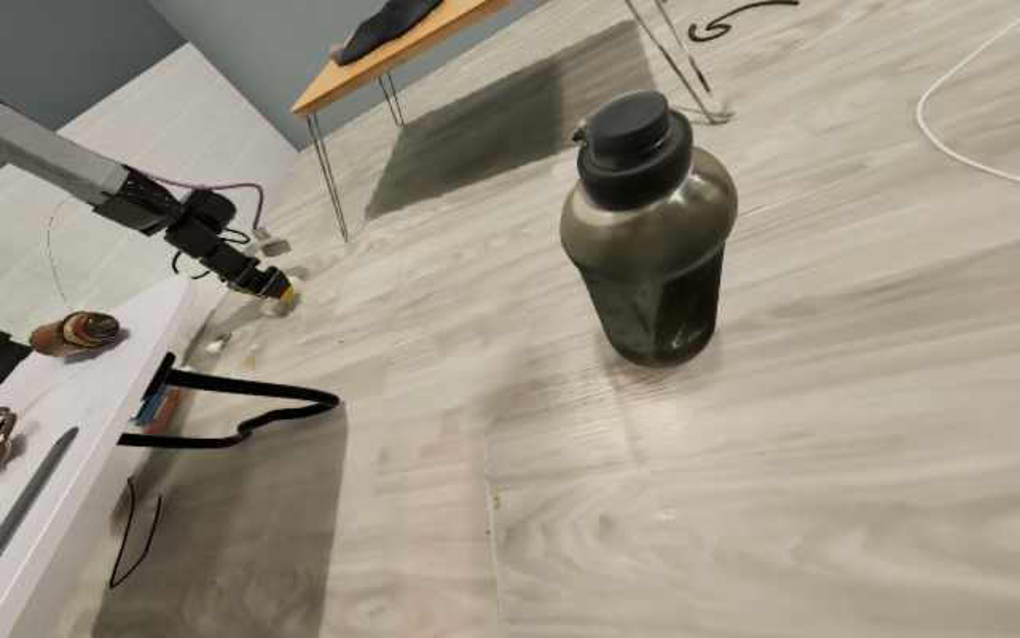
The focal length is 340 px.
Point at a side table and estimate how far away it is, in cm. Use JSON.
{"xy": [335, 78], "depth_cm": 57.0}
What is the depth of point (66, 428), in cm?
23.6
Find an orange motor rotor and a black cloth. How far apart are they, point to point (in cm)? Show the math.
Orange motor rotor: pixel (75, 326), depth ≈ 27.0 cm
Black cloth: pixel (413, 11), depth ≈ 51.7 cm
Difference in the image plane ≈ 51.1 cm
Depth difference = 51.7 - 27.0 = 24.7 cm
Total distance = √(difference in the image plane² + depth difference²) = √(51.1² + 24.7²) = 56.8 cm
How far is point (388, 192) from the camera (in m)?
0.81
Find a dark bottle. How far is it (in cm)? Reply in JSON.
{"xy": [684, 233], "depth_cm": 19.3}
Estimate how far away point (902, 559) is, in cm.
21.6
